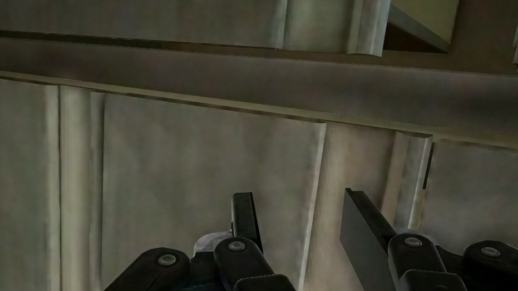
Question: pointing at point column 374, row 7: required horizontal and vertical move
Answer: Jog 2.8 cm to the right and 6.9 cm up.

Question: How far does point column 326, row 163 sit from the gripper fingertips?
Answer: roughly 3.4 cm

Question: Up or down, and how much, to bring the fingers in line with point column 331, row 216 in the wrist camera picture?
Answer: 1.2 cm down in the tool frame.

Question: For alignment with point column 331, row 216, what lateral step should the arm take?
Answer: It comes to 1.9 cm to the right.

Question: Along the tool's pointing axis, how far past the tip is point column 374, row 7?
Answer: Estimated 2.6 cm.

